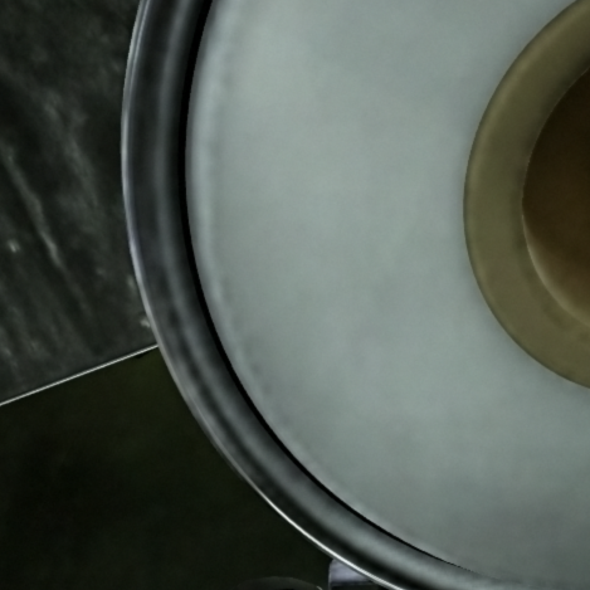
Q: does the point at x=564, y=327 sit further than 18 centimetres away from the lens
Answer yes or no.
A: no
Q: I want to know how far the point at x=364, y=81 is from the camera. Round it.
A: 7 centimetres
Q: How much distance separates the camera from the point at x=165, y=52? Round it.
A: 7 centimetres
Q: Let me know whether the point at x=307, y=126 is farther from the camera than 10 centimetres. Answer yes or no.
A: no
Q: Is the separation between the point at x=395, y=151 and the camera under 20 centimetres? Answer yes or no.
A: yes
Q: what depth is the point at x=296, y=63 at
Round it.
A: 7 centimetres
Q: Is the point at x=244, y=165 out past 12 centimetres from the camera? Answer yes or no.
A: no
